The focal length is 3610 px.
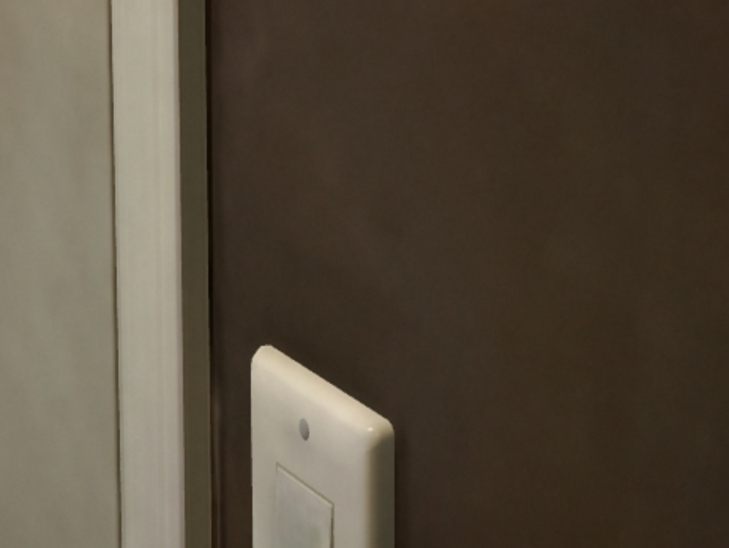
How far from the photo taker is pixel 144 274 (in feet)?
3.240

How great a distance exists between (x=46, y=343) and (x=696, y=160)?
379 millimetres

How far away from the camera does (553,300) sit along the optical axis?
803 millimetres

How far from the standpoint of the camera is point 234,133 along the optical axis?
936 millimetres

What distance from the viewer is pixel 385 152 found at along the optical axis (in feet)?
2.831

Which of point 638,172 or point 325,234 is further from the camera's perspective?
point 325,234

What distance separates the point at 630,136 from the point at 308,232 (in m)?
0.160

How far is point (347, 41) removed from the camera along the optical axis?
872 millimetres

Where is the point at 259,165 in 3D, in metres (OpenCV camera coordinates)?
(-0.027, -0.028, 0.926)

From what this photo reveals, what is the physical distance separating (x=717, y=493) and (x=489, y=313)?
0.311 ft

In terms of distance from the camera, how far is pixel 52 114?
3.445 ft

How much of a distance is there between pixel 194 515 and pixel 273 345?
0.234ft

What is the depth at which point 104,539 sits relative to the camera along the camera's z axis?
1062 millimetres

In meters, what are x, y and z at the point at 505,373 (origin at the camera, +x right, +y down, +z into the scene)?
(0.032, 0.023, 0.827)

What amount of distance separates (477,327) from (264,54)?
4.54 inches

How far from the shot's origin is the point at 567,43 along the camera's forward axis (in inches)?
30.73

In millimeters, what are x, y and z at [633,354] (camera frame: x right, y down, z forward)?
(58, 17, 776)

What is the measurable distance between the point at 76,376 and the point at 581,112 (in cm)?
32.0

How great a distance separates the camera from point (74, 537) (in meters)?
1.083
